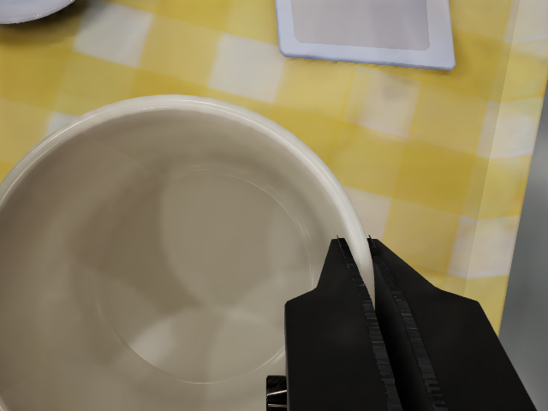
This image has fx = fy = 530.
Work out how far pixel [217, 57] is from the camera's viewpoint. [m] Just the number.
0.236
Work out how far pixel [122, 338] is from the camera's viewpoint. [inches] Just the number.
7.1
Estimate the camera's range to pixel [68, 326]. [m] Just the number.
0.159
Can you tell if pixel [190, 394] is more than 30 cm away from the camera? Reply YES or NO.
NO.
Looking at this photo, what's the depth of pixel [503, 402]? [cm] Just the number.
6.4
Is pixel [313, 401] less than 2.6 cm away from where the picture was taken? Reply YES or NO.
NO.
